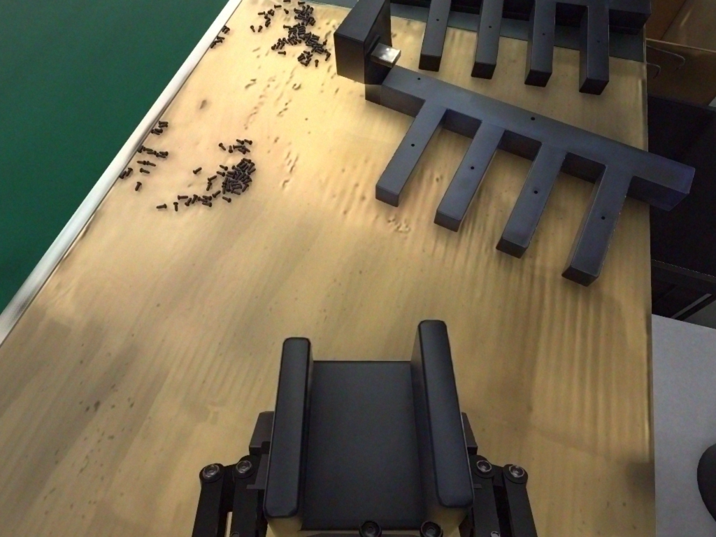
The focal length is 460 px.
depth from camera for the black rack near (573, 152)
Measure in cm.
about 29.2 centimeters
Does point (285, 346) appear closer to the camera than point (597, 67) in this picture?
yep
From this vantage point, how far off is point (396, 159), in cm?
about 29.4 centimeters
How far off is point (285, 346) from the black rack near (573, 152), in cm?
about 22.7 centimeters
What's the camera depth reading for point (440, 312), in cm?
about 26.1 centimeters
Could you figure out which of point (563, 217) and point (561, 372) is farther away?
point (563, 217)
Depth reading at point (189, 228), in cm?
about 28.6 centimeters
